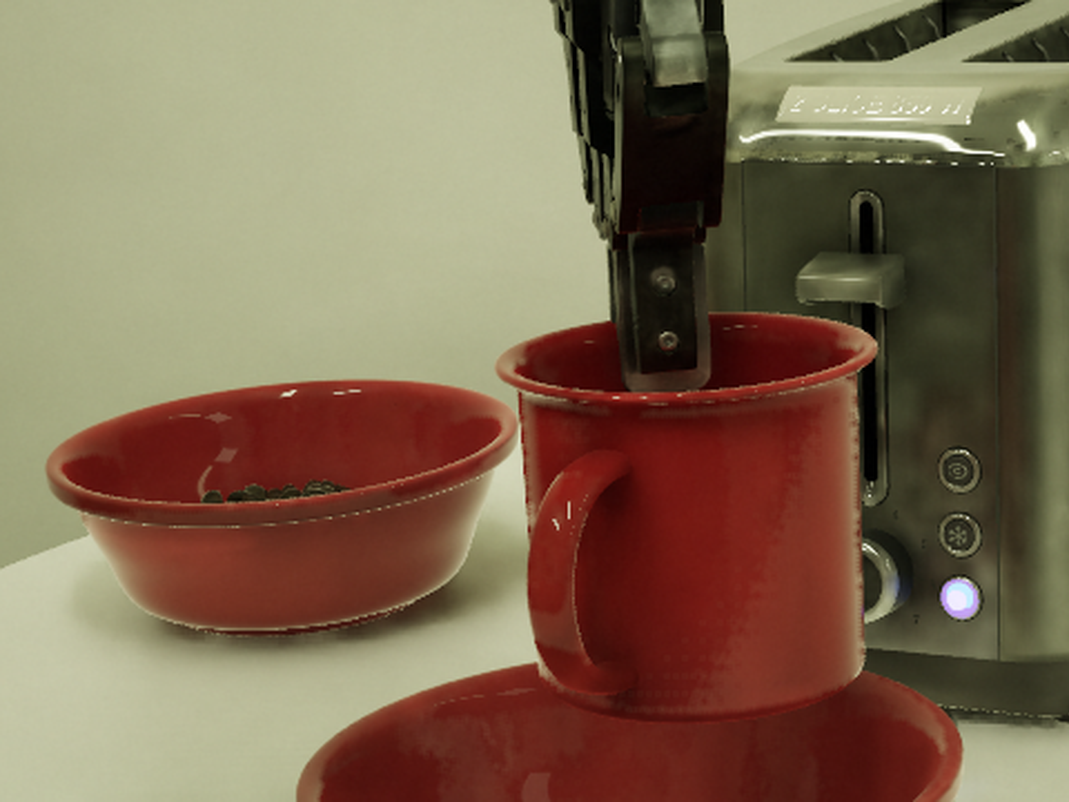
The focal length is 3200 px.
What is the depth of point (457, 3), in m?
1.387
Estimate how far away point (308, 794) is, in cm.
77.8
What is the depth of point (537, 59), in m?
1.398
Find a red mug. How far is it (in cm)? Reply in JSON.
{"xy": [758, 546], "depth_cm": 74.0}
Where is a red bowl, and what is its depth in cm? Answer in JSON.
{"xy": [422, 511], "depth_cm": 106.3}
